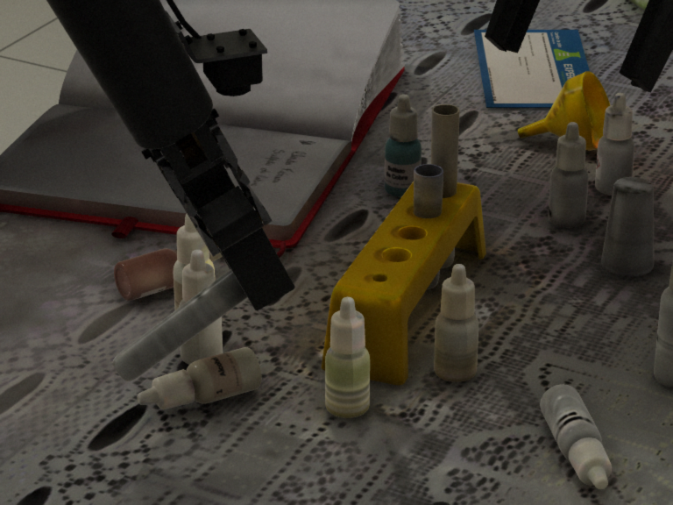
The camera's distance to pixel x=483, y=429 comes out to 100.5cm.
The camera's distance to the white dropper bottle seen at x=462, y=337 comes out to 102.8cm.
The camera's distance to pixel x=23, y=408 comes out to 102.3cm.
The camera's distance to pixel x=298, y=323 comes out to 109.8cm.
